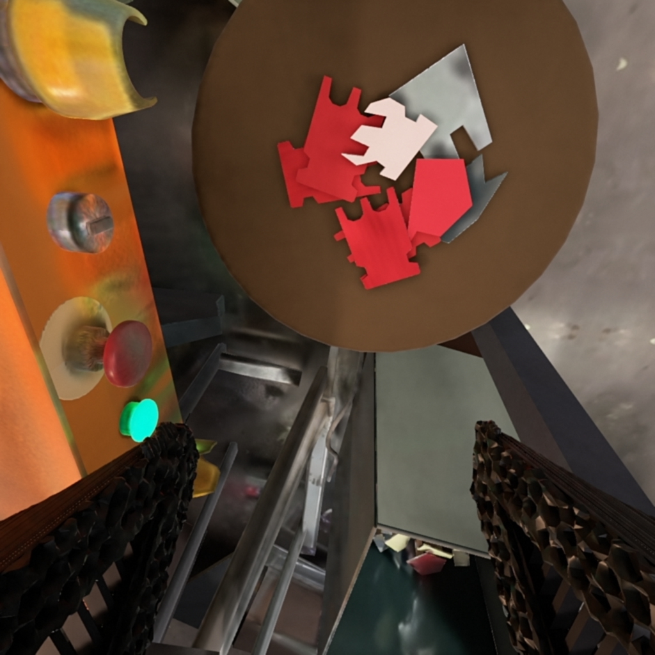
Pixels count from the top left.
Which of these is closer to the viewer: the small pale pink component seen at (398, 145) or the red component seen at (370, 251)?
It looks like the small pale pink component is nearer.

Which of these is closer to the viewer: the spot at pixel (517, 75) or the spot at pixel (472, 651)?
It looks like the spot at pixel (517, 75) is nearer.

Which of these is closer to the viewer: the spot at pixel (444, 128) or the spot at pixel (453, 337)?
It looks like the spot at pixel (444, 128) is nearer.

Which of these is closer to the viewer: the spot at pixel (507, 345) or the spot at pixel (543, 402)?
It looks like the spot at pixel (543, 402) is nearer.

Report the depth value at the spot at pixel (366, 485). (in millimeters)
It's 389 millimeters away.

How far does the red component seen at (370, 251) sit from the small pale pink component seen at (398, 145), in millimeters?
I get 83 millimeters.

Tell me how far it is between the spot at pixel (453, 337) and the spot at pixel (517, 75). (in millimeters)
Straight line: 210 millimeters.

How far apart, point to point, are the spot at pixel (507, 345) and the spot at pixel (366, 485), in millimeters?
~212 millimeters

